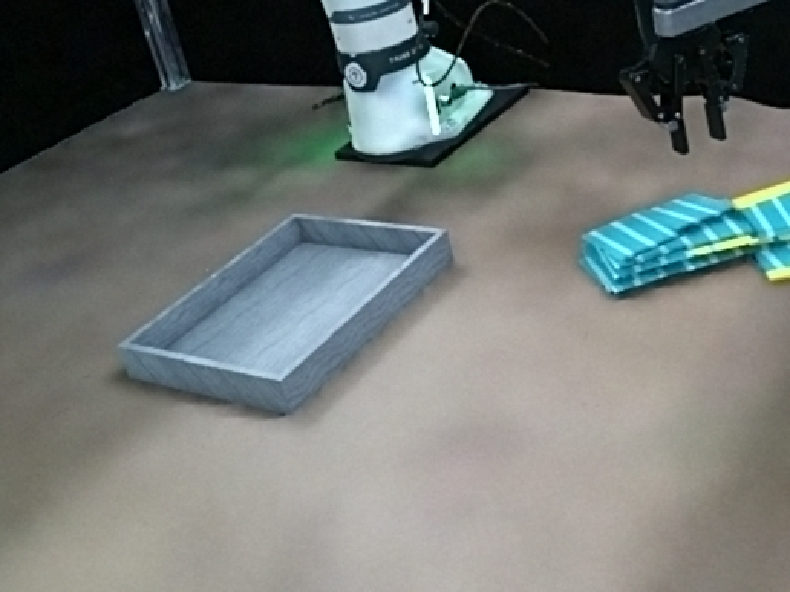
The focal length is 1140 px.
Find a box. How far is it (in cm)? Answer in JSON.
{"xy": [303, 317], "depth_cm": 120.9}
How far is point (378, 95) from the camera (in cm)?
151.0
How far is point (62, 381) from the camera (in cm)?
119.8
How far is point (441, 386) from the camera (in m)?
1.052
